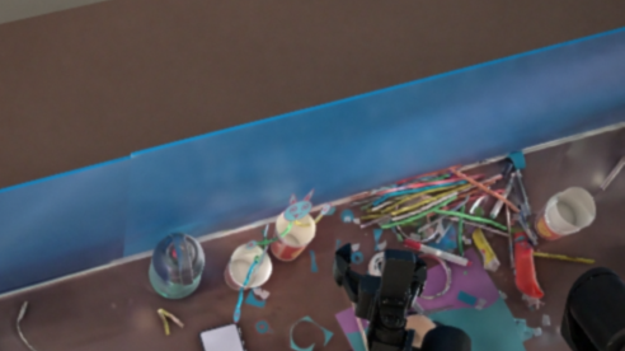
the red utility knife at (525, 276)–the teal paper sheet at (498, 326) distance (cm) = 10
the paper cup at (565, 220) width across (cm) = 9
the red utility knife at (525, 276) range from camera (cm) = 252
